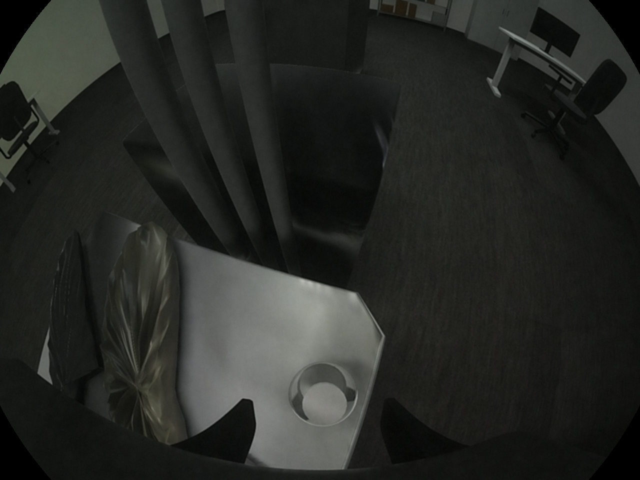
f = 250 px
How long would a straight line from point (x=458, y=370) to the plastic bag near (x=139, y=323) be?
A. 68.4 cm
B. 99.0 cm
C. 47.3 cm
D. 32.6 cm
B
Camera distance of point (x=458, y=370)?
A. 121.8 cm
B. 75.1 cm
B
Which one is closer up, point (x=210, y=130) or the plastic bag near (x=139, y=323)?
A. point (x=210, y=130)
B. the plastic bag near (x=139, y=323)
A
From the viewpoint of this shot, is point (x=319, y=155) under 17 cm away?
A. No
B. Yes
A
